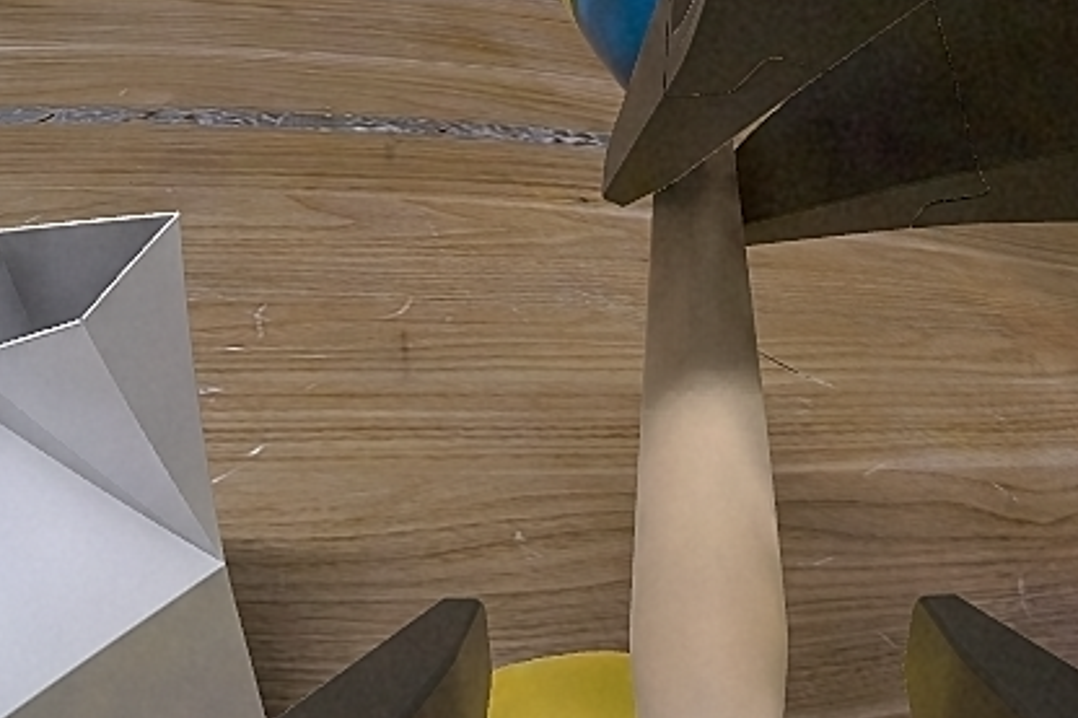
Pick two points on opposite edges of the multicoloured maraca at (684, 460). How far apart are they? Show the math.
Actual size ≈ 1.5 cm
Endpoints: (638, 460), (768, 460)
Size in pixels = 768 - 638 = 130 px
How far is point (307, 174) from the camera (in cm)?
41.8
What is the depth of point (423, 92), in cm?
51.6
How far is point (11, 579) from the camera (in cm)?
13.6
